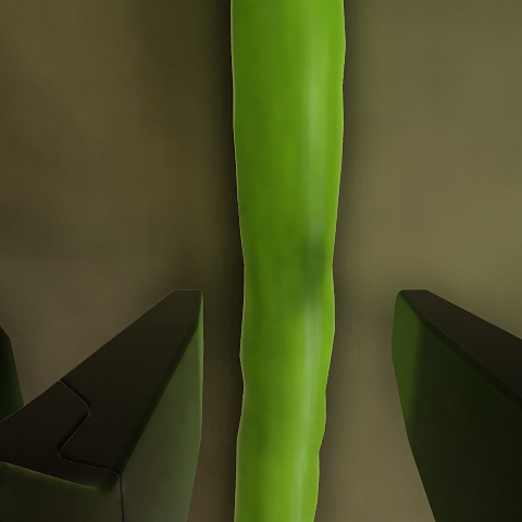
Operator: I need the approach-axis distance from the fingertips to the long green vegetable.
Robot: 0.3 inches
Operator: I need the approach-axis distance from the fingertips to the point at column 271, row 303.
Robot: 0.2 inches
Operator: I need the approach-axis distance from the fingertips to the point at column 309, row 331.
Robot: 0.2 inches
